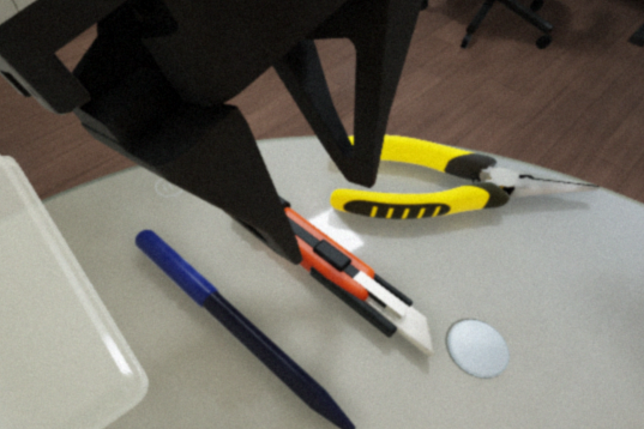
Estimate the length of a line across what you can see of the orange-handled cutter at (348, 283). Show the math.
Physical size ≈ 2.2 cm
Opposite edges: (338, 298), (365, 263)
Size in the image = √((365 − 338)² + (298 − 263)²) = 44 px
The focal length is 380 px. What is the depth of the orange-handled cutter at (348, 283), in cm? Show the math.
Depth = focal length × physical size / size in the image = 380 × 2.2 / 44 = 19.0 cm
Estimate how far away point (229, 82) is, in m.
0.073
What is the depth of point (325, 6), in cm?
8.0
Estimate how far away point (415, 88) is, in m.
1.521
